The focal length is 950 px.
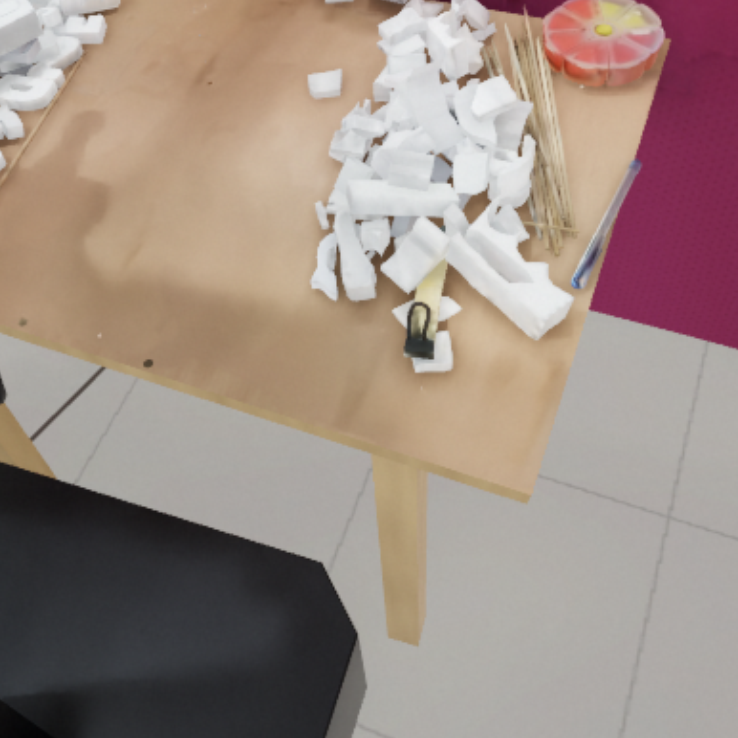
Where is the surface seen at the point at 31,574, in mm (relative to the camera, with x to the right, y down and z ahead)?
(-379, 230, 1061)

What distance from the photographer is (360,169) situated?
776 millimetres

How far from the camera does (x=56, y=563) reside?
1067 millimetres

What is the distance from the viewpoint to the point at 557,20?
88.3 cm

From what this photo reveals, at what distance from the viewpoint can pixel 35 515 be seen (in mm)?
1099

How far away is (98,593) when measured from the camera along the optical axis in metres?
1.047

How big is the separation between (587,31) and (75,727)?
0.844 metres

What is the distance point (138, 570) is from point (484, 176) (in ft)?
1.970

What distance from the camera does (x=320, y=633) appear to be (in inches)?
40.04

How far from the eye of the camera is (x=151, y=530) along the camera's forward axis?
1.084 metres

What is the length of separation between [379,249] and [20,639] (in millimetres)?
611

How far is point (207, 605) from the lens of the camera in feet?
3.401

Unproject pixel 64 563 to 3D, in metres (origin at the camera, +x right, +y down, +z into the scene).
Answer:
(-0.344, 0.218, 1.067)

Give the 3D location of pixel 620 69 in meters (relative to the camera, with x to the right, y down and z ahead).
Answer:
(0.222, -0.266, 0.849)

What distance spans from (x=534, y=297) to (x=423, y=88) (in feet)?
0.684

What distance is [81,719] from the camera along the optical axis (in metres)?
0.978
